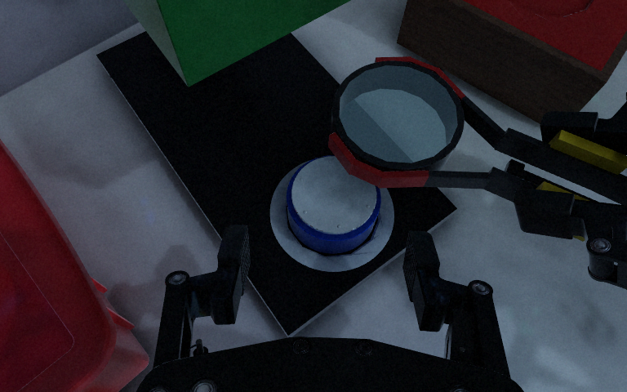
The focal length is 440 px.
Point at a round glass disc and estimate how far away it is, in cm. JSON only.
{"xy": [402, 95], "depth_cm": 18.3}
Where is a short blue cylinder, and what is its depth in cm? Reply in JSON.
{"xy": [319, 193], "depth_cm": 20.0}
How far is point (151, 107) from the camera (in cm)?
24.4
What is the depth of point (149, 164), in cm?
24.2
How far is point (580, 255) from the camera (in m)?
0.224
